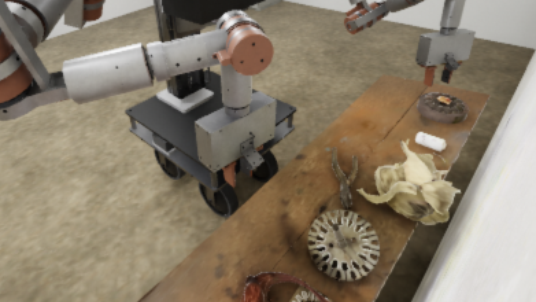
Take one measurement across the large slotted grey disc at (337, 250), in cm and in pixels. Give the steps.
Real size ~ 14.0 cm
Opposite edges: (320, 268), (367, 221)
Size in the image = sqrt((367 - 320)**2 + (268 - 221)**2) = 66 px
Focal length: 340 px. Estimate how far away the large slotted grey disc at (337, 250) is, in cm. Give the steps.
Distance = focal length * real size / size in the image = 340 * 14.0 / 66 = 72.1 cm
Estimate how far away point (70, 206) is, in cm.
146.2
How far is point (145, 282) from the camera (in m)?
1.168
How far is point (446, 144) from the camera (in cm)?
94.3
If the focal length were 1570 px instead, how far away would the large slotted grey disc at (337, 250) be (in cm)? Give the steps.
Distance = focal length * real size / size in the image = 1570 * 14.0 / 66 = 333.0 cm
